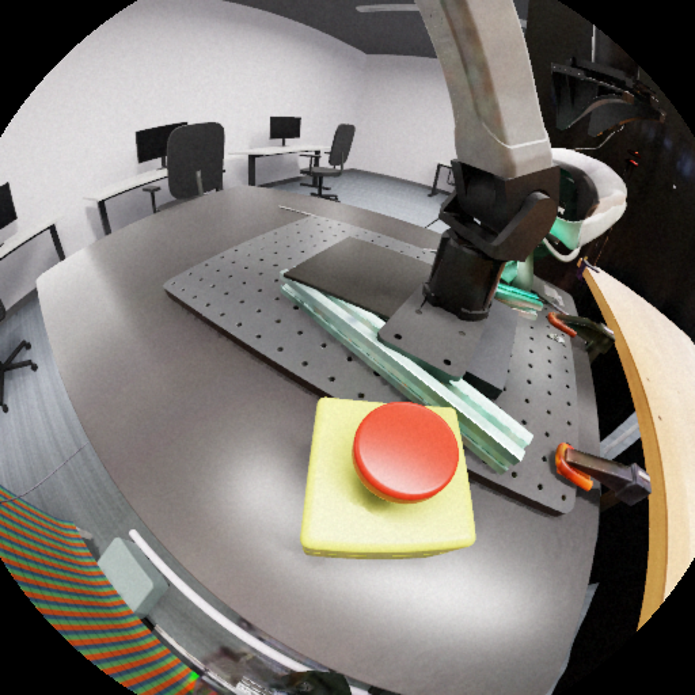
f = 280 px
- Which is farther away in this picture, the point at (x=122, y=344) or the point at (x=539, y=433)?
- The point at (x=122, y=344).
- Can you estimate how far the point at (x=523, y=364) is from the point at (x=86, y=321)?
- 49.6 centimetres.
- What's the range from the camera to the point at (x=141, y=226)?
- 45.5 centimetres.
